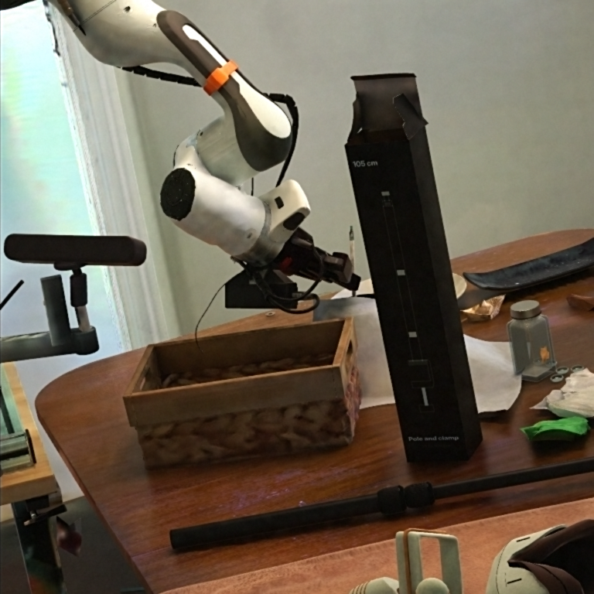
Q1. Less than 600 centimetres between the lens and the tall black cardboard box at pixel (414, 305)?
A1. Yes

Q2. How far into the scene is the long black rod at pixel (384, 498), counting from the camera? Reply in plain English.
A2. 273 centimetres from the camera.

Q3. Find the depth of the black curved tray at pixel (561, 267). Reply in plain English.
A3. I'd estimate 347 centimetres.

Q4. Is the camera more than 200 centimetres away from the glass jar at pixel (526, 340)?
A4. Yes

